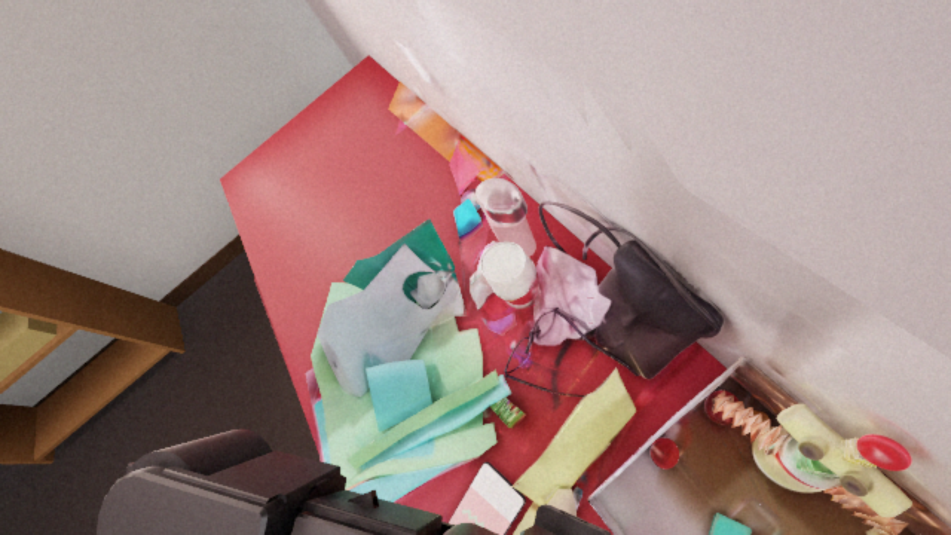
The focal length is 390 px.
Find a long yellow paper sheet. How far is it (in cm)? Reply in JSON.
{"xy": [590, 424], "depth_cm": 55.2}
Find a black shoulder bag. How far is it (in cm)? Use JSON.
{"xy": [629, 308], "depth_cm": 54.0}
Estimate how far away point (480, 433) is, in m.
0.625
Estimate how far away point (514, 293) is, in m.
0.627
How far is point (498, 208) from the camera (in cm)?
60.2
